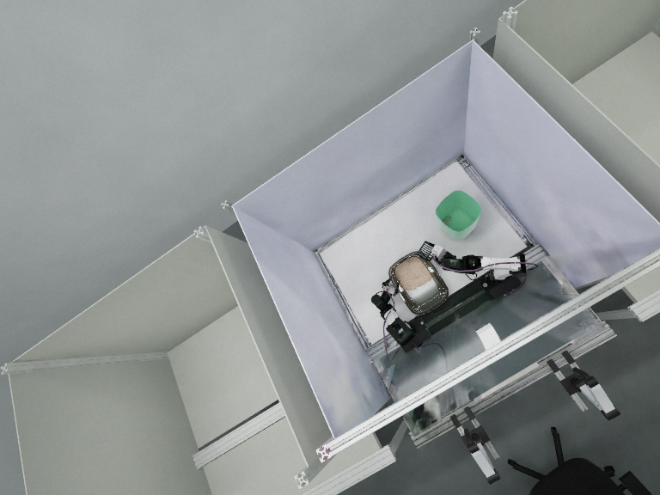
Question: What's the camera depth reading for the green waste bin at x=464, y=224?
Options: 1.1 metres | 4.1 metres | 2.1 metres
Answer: 2.1 metres

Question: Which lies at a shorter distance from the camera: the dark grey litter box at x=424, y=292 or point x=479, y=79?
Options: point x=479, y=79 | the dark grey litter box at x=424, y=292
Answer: point x=479, y=79

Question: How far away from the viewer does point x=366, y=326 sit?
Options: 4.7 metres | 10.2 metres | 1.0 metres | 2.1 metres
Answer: 2.1 metres

